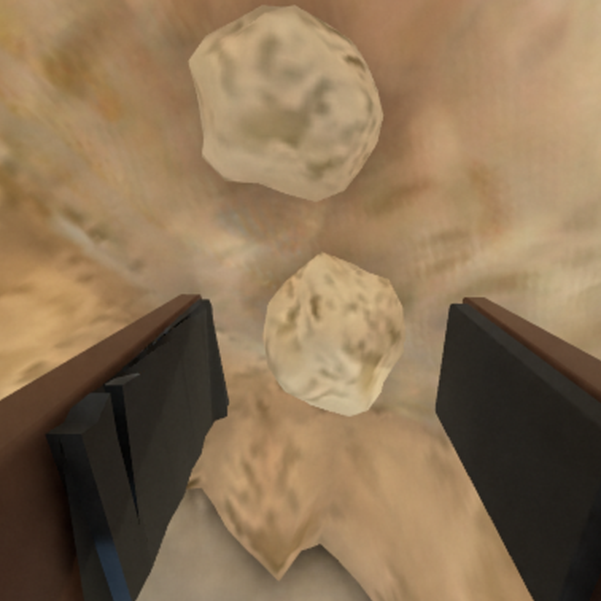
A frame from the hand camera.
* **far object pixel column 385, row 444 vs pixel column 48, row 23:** pixel column 385, row 444
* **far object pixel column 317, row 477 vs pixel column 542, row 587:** pixel column 317, row 477
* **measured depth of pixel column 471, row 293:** 7.5 cm
